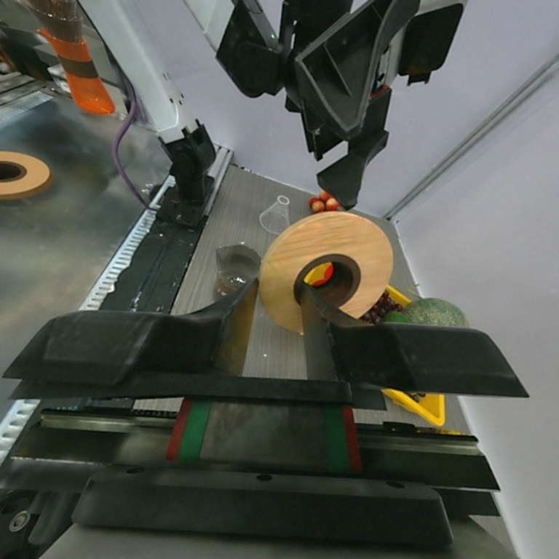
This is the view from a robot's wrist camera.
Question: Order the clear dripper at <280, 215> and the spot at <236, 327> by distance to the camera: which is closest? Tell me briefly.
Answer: The spot at <236, 327> sits closer.

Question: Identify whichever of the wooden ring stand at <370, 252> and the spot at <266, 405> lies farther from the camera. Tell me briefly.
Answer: I'd go with the wooden ring stand at <370, 252>.

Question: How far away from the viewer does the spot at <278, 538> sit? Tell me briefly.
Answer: Looks like 2.1 centimetres.

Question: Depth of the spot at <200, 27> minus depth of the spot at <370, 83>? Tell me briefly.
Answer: Depth difference is 7.4 centimetres.

